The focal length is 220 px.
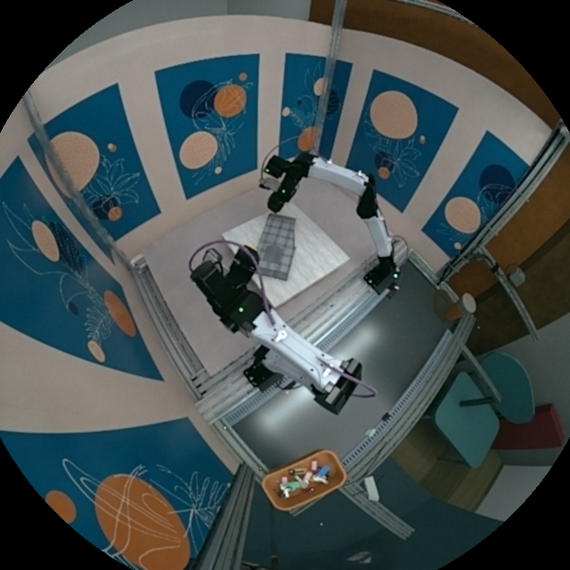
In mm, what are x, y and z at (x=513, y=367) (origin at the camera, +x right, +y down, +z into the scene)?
(1254, 452, 695)

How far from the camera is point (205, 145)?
76.1 cm

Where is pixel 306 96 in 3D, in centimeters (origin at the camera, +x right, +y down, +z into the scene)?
(10.9, -93.9, 82.8)

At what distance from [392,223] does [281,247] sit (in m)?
0.647

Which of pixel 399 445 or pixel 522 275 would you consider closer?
pixel 522 275

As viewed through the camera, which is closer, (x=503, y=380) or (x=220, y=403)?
(x=220, y=403)

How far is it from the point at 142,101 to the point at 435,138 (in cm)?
109.5

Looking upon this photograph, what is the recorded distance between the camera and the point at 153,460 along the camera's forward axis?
23.7cm

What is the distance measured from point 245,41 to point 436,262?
4.290 feet

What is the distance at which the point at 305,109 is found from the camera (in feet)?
2.950

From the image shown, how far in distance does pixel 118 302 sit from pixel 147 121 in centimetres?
62.4

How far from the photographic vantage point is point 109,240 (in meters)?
0.727

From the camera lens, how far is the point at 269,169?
666mm

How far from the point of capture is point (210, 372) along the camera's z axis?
701mm

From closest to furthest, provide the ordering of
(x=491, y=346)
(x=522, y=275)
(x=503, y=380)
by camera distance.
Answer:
(x=522, y=275) → (x=503, y=380) → (x=491, y=346)

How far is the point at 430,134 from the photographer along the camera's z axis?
623mm

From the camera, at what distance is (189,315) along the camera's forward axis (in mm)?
792
